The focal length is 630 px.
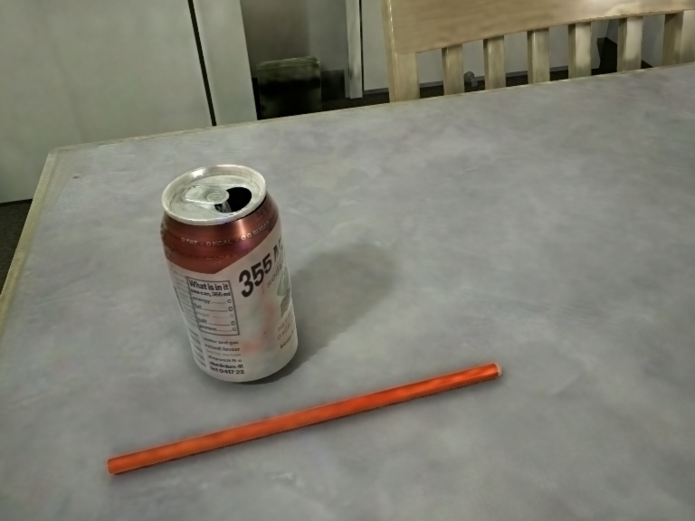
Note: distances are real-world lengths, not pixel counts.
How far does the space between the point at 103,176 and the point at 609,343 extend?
18.11 inches

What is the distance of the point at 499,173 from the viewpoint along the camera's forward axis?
57.0 centimetres

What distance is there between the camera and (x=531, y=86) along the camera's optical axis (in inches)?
27.97

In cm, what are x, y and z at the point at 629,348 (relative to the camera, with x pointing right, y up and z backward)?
(17.7, -5.6, -39.9)

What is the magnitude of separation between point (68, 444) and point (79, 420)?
1.7cm

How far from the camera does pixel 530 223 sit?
19.99 inches

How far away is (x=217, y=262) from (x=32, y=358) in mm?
181

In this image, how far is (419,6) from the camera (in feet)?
2.312

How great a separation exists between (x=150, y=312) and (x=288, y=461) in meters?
0.163

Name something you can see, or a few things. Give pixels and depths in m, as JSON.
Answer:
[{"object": "red straw", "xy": [479, 375], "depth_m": 0.378}]

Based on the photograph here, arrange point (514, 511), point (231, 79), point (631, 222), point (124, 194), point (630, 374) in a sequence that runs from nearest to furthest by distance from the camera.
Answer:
point (514, 511), point (630, 374), point (631, 222), point (124, 194), point (231, 79)

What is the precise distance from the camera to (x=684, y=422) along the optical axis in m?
0.355

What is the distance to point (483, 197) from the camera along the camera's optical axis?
0.540 m

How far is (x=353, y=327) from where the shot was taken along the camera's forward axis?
0.425 meters

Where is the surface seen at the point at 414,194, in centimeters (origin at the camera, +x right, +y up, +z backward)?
(5.7, 5.7, -54.8)

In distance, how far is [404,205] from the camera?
536 mm

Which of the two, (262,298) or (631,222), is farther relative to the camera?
(631,222)

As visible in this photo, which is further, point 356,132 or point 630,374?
point 356,132
